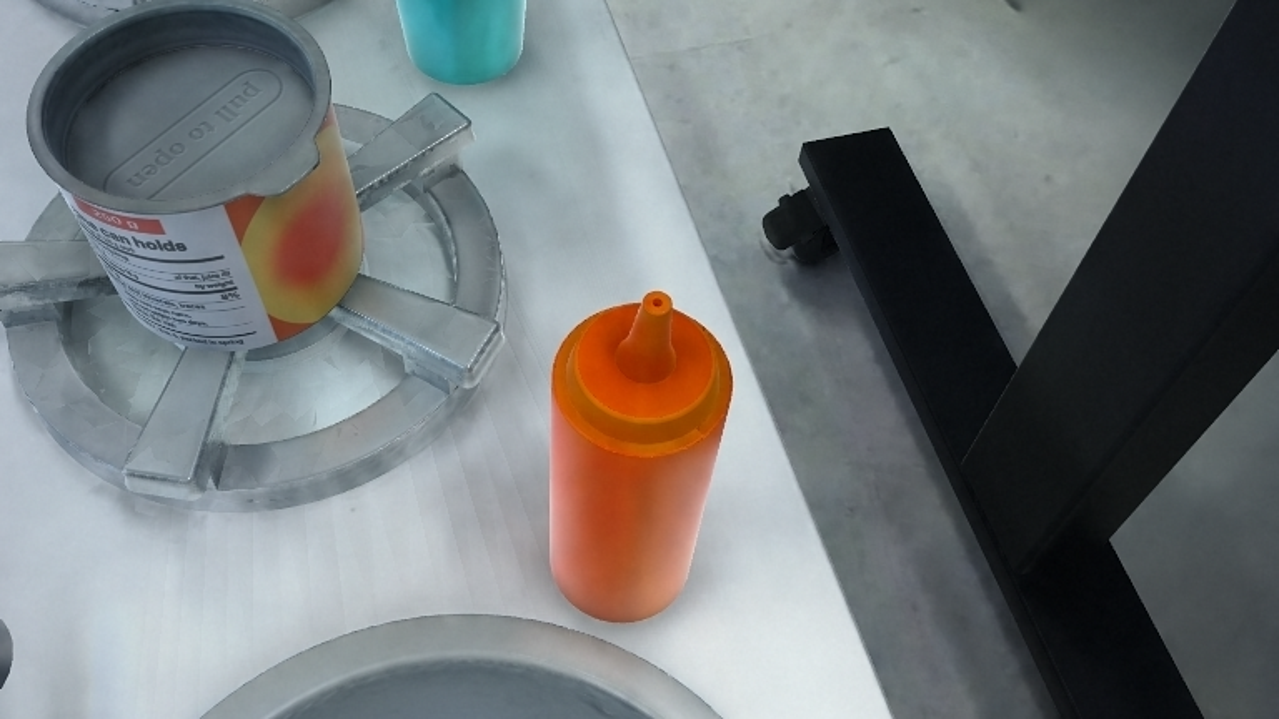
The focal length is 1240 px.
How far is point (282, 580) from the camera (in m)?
0.301
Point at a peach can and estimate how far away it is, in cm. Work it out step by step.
Position in the image: (308, 245)
Edges: (111, 281), (357, 204)
Size in the image = √((357 − 111)² + (281 − 204)²) = 258 px
True size ≈ 6.0 cm
Depth = focal length × true size / size in the image = 1240 × 6.0 / 258 = 28.8 cm
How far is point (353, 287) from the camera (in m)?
0.319
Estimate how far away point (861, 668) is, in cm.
29.9
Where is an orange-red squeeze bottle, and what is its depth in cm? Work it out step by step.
Position in the image: (633, 490)
Edges: (549, 461), (714, 464)
Size in the image = √((714 − 549)² + (464 − 461)²) = 165 px
True size ≈ 3.4 cm
Depth = focal length × true size / size in the image = 1240 × 3.4 / 165 = 25.6 cm
